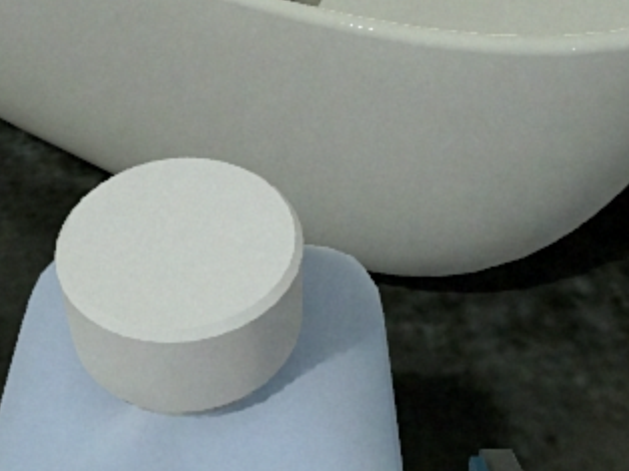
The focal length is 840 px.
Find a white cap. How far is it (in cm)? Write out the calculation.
Position in the image: (215, 265)
Endpoints: (179, 158), (179, 412)
Apparent size = 412 - 158 = 254 px
Real size ≈ 3.6 cm
Depth = focal length × real size / apparent size = 840 × 3.6 / 254 = 11.9 cm
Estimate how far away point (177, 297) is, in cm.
10.4
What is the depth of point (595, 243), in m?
0.331
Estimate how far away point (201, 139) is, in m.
0.268
